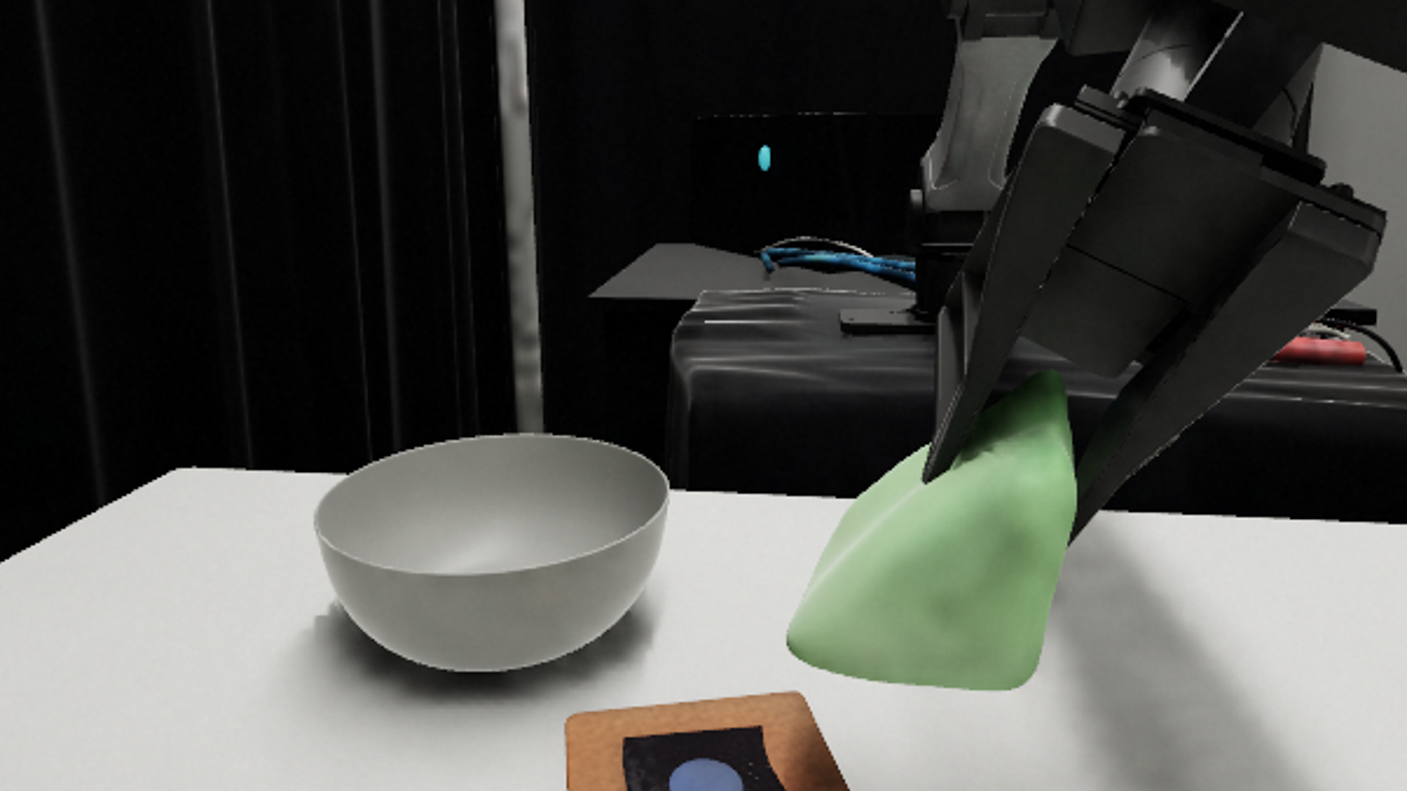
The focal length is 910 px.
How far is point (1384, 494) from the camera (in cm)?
62.1
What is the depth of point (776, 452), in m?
0.67
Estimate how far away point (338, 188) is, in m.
1.28
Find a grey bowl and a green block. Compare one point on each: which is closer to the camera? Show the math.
Grey bowl: pixel (560, 567), depth ~ 37.9 cm
Green block: pixel (963, 579), depth ~ 24.2 cm
Comparison: 24.2 < 37.9
Closer to the camera: green block
